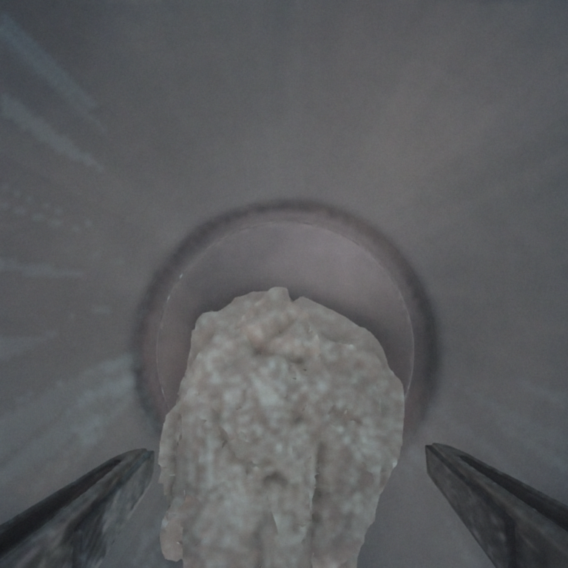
Tell me: pixel (415,551) or the white crumpled trash located at (265,460), which is nearer the camera?
[A] the white crumpled trash located at (265,460) [B] pixel (415,551)
=> [A]
Given pixel (432,234) and pixel (152,370), return the one closer to the camera.
[A] pixel (152,370) [B] pixel (432,234)
=> [B]
Does pixel (193,506) fall at a range of less than 110 mm from the camera?
[A] No [B] Yes
=> [B]
depth of pixel (333,216)
[A] 82 mm [B] 165 mm [C] 40 mm [D] 334 mm
=> [B]
Checking: how far is pixel (325,160) from my camera right now?
[A] 30 mm [B] 238 mm [C] 59 mm [D] 119 mm
=> [D]
Does pixel (320,188) fall at a range of less than 400 mm from the camera?
[A] Yes [B] No
=> [A]
